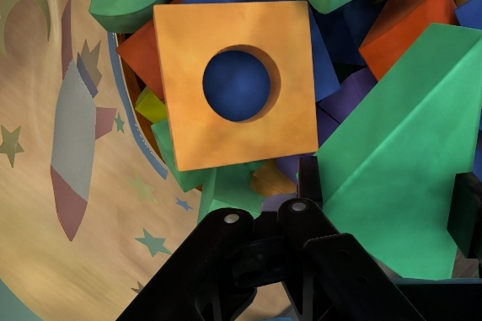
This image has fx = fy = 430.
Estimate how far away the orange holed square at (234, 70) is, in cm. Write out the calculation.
Real size: about 7.6 cm
Edges: (229, 2), (243, 162)
Apparent size = sqrt((243 - 229)^2 + (162 - 2)^2) = 161 px
Distance from the camera = focal length * real size / apparent size = 430 * 7.6 / 161 = 20.3 cm
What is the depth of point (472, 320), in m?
0.084
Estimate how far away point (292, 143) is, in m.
0.221
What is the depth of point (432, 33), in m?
0.151
